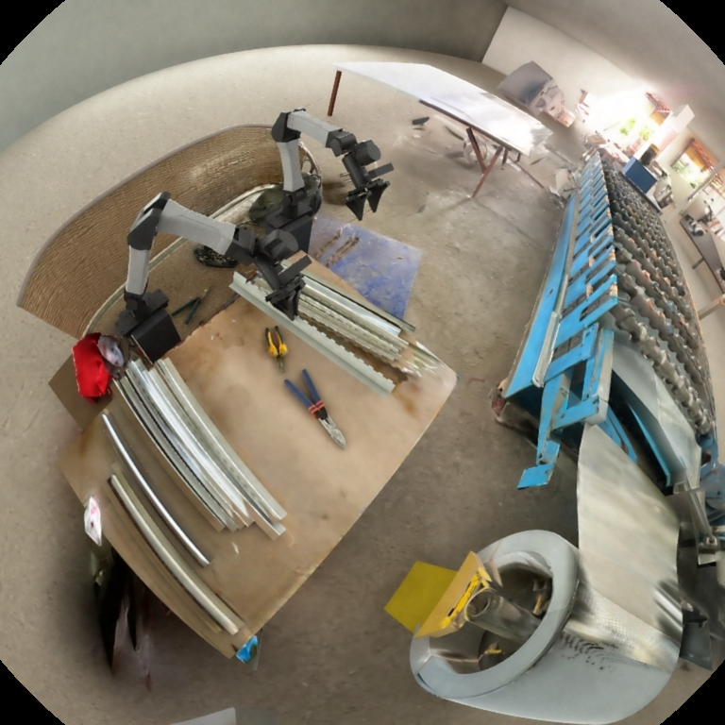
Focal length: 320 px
Quick one: depth of the cream folded strip located at (151,530)? 625mm.
What is the depth value of the long notched metal strip located at (336,353)? 863mm.
What's the distance to the single white strip located at (148,491) from the camera position? 653mm.
